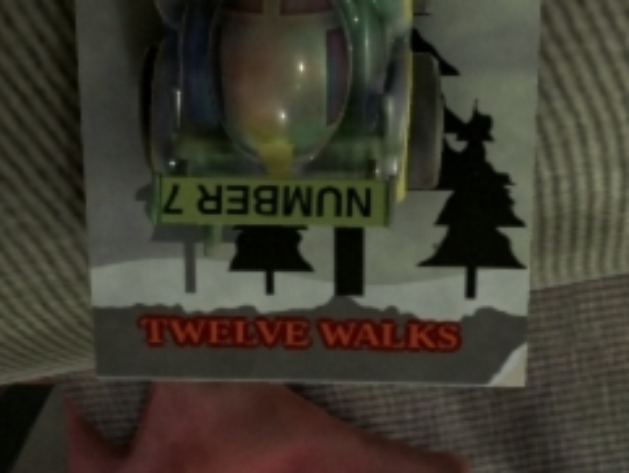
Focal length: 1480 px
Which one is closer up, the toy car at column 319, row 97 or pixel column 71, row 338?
toy car at column 319, row 97
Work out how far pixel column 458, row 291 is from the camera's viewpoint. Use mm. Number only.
350
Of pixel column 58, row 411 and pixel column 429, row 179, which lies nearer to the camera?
pixel column 58, row 411
